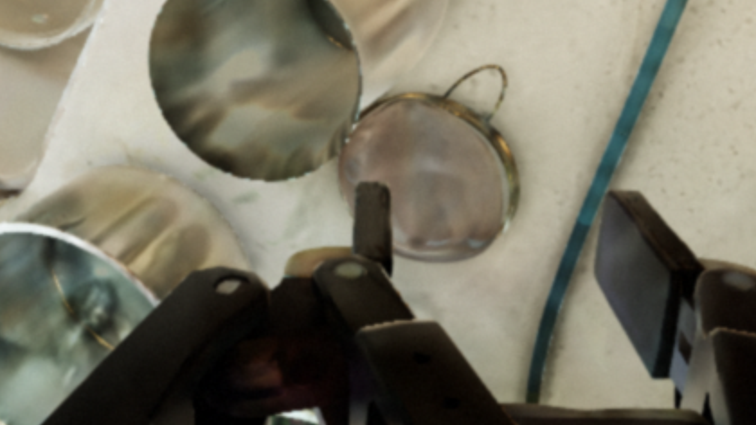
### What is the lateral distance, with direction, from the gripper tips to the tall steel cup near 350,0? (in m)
Left: 0.033 m

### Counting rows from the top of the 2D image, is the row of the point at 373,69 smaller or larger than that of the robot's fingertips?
Smaller

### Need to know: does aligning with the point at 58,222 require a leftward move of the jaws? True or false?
True

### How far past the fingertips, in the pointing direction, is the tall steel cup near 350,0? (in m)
About 0.118 m

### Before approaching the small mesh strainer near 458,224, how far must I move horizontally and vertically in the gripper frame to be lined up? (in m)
Right: 0.021 m and down: 0.098 m

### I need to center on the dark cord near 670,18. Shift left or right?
Right

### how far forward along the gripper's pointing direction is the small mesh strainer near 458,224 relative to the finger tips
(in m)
About 0.198 m

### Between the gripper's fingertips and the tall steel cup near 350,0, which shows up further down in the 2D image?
The gripper's fingertips

